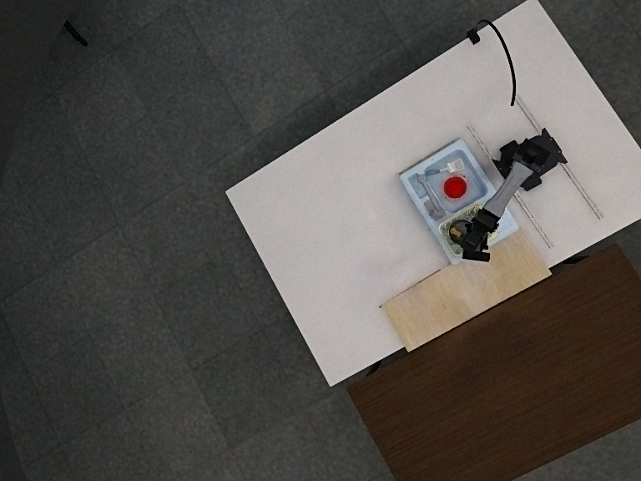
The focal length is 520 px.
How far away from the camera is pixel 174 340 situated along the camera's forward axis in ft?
10.25

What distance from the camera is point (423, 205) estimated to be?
2034 millimetres

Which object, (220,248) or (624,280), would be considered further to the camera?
(220,248)

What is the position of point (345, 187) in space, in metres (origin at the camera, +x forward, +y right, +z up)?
(2.207, 0.104, 0.223)

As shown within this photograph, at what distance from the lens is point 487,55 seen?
2.11 metres

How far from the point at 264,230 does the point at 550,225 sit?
45.59 inches

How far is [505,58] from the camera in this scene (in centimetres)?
209.8

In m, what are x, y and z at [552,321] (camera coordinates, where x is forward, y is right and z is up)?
(2.024, 0.893, -0.314)

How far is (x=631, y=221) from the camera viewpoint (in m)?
1.97

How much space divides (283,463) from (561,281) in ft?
5.98

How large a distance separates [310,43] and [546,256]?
1831mm

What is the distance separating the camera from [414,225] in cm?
213.7

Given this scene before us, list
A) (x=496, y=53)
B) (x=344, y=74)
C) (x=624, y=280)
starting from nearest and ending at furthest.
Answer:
1. (x=624, y=280)
2. (x=496, y=53)
3. (x=344, y=74)

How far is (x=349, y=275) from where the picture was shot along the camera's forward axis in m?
2.18

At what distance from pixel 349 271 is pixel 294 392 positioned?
3.582 feet

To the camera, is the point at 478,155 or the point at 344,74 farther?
the point at 344,74

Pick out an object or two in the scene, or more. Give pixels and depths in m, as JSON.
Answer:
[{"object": "red pot", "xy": [454, 192], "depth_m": 2.072}]

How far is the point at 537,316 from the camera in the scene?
2.04m
